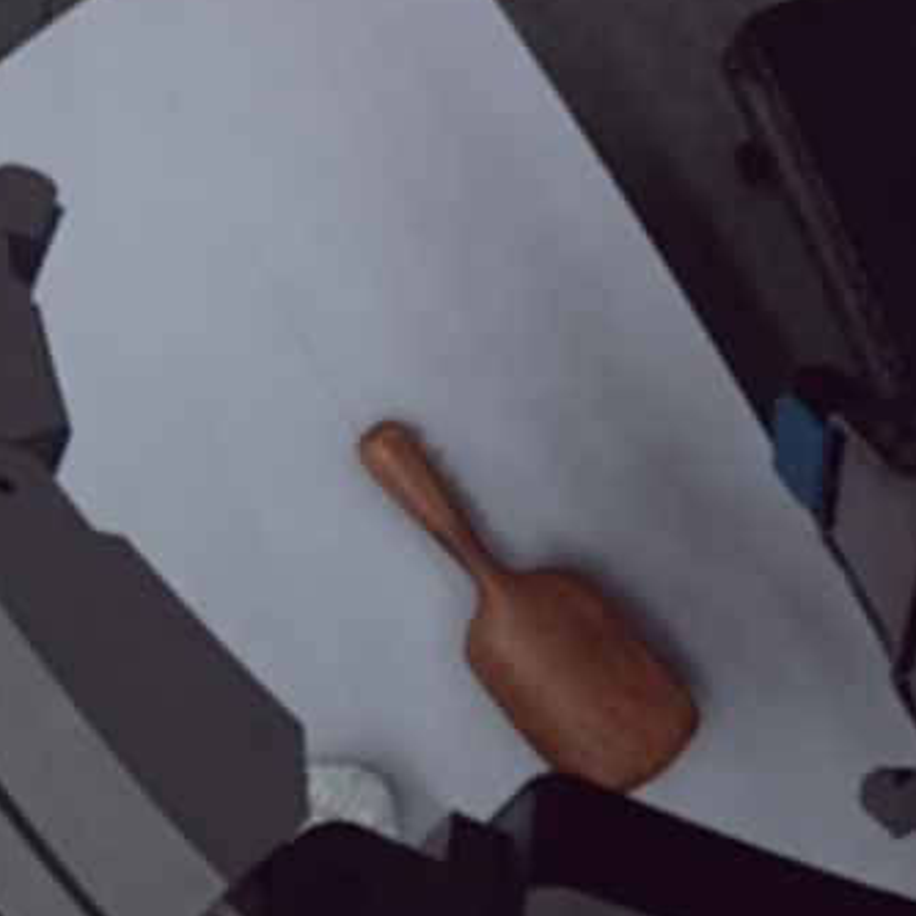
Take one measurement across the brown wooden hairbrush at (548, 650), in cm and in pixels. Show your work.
Actual span ≈ 24.1 cm
Edges: (357, 443), (661, 772)
Span in pixels = √((661 - 357)² + (772 - 443)²) = 448 px
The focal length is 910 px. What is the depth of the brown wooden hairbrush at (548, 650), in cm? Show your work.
Distance from the camera = focal length · actual span / span in pixels = 910 · 24.1 / 448 = 49.0 cm
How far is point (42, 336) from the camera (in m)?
0.126
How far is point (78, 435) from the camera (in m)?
0.501
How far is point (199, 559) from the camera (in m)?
0.500
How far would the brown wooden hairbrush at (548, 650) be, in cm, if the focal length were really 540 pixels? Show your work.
Distance from the camera = focal length · actual span / span in pixels = 540 · 24.1 / 448 = 29.0 cm
